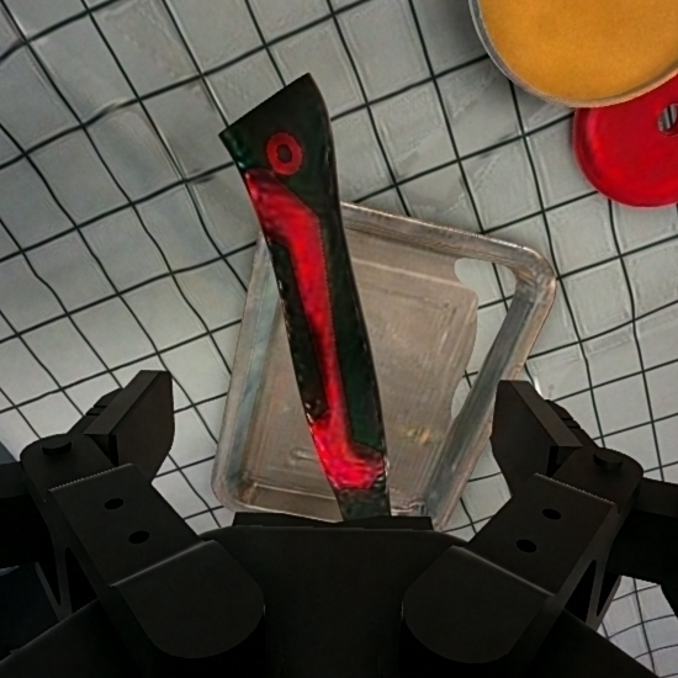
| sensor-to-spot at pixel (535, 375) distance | 37.9 centimeters |
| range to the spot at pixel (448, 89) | 29.2 centimeters |
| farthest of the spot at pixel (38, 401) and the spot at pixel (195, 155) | the spot at pixel (38, 401) |
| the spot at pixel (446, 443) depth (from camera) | 40.8 centimeters |
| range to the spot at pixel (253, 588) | 6.1 centimeters |
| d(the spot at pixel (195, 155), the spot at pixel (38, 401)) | 21.1 centimeters |
